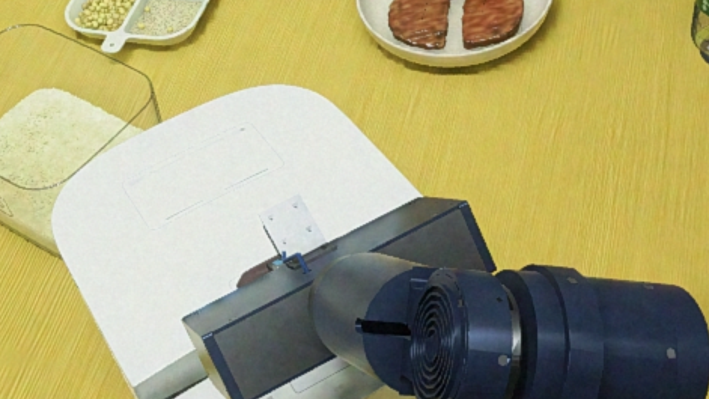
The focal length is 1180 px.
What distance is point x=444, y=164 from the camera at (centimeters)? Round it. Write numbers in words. One hundred fourteen centimetres.
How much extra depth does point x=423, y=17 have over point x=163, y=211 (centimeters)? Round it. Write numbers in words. Forty centimetres.
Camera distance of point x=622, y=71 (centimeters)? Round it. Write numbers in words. One hundred nineteen centimetres.
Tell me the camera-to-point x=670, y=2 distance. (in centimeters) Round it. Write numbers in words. One hundred twenty-five centimetres.
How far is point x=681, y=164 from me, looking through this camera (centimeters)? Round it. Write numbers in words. One hundred ten centimetres.
